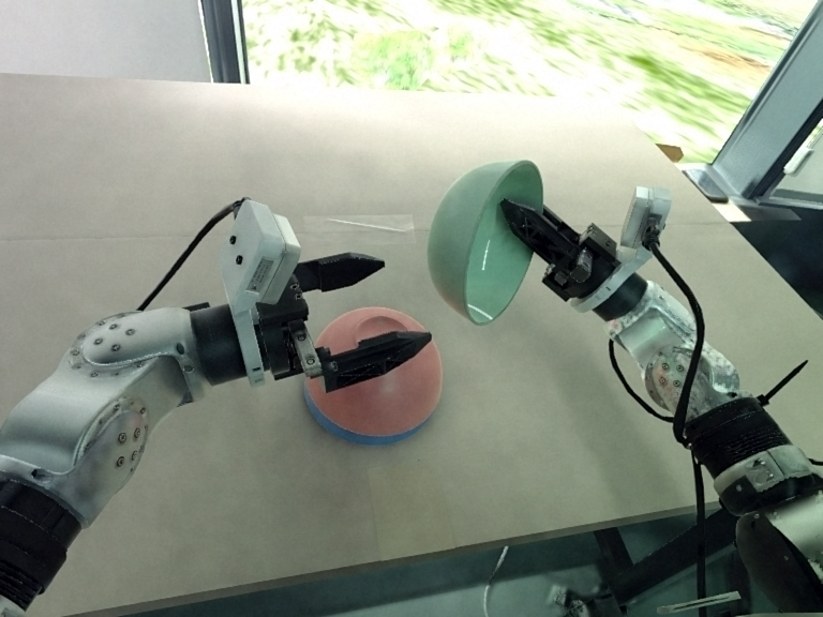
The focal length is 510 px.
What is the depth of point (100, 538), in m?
0.39
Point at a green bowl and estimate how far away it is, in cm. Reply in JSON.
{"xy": [470, 266], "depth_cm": 46.1}
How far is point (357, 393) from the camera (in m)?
0.43
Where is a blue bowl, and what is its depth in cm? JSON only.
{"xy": [318, 414], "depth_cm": 46.8}
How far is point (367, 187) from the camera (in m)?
0.73
